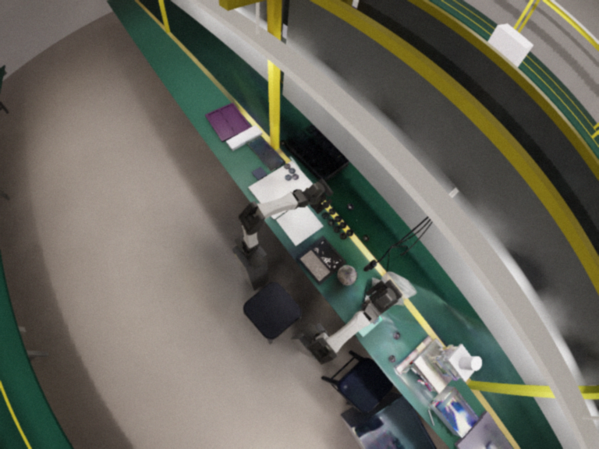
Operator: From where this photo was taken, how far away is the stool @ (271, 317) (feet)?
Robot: About 5.7 feet.
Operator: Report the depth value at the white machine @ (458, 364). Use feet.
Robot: It's about 3.7 feet away.
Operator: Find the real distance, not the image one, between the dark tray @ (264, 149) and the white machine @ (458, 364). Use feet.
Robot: roughly 5.5 feet
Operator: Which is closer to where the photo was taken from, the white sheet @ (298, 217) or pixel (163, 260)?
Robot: Going with the white sheet @ (298, 217).
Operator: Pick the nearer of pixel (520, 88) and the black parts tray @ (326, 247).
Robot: It looks like pixel (520, 88) is nearer.
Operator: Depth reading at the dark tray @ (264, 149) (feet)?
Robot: Roughly 6.1 feet.
